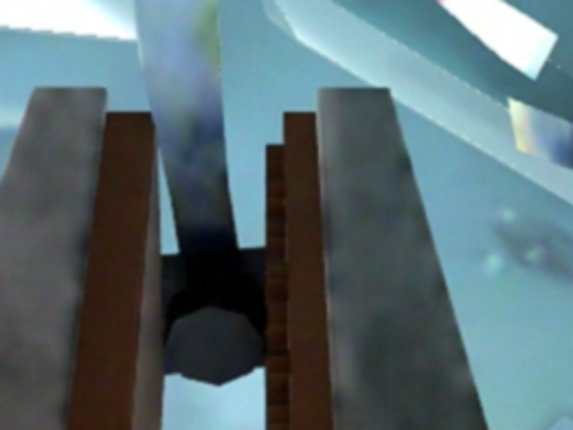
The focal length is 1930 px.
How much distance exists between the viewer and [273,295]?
0.103 metres

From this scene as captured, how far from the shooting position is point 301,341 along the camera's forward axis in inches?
3.77

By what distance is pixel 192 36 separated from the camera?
4.39 inches

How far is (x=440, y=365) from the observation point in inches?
3.65

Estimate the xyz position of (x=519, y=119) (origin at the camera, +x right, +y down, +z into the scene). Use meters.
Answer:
(0.024, -0.010, 0.197)

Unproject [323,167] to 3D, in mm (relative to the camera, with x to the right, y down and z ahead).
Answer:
(2, -3, 108)

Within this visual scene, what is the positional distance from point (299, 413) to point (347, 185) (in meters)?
0.019

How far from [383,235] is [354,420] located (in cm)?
1.5

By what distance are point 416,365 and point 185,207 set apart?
0.029 m

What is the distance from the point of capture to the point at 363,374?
9.2cm

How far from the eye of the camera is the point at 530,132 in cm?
19.6

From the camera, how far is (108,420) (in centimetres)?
9.0

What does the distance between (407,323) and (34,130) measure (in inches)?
1.07

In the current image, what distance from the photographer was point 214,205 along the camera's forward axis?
0.388 feet

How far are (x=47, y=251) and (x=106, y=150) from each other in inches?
0.46

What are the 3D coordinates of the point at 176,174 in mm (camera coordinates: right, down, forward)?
(-7, -2, 116)

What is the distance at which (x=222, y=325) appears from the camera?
0.388ft
